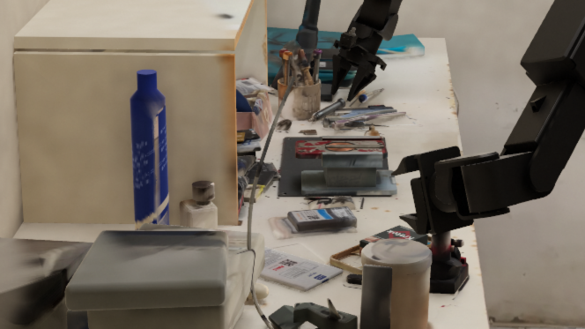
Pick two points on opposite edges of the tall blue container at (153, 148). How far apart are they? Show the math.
Physical span ≈ 5.3 cm
Opposite edges: (132, 150), (167, 148)
Apparent span = √((167 − 132)² + (150 − 148)²) = 35 px
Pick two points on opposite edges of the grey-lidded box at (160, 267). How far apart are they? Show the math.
Physical span ≈ 18.5 cm
Opposite edges: (75, 271), (227, 265)
Apparent span = √((227 − 75)² + (271 − 265)²) = 152 px
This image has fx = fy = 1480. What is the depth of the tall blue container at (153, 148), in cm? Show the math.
Distance = focal length × physical span ÷ apparent span = 1480 × 5.3 ÷ 35 = 224.1 cm
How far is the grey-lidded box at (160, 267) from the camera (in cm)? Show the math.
Distance = focal length × physical span ÷ apparent span = 1480 × 18.5 ÷ 152 = 180.1 cm
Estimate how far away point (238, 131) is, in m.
2.685
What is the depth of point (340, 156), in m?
2.476
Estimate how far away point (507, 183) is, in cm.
176.5
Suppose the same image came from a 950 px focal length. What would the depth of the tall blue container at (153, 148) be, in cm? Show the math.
Distance = focal length × physical span ÷ apparent span = 950 × 5.3 ÷ 35 = 143.9 cm
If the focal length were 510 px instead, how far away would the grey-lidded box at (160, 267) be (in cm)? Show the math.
Distance = focal length × physical span ÷ apparent span = 510 × 18.5 ÷ 152 = 62.1 cm
